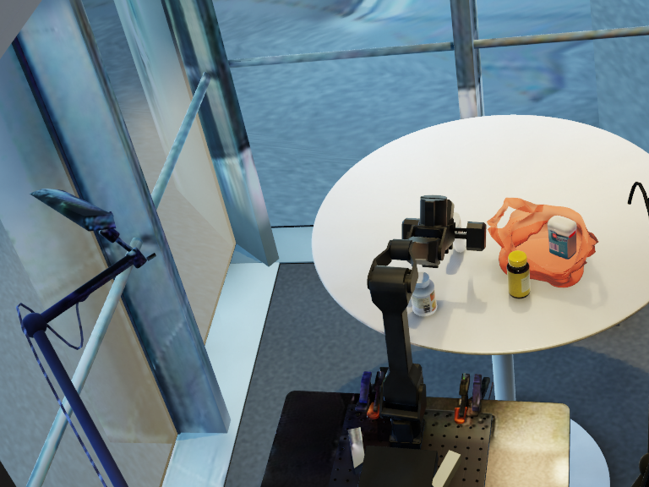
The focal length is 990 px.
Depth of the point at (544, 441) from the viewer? 1.97 m.
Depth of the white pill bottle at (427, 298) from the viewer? 2.19 m.
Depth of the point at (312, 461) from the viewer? 2.03 m.
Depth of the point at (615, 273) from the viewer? 2.23 m.
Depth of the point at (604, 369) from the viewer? 3.37 m.
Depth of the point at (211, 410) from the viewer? 3.34 m.
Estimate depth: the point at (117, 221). 2.80 m.
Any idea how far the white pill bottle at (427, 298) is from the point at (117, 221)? 1.04 m.
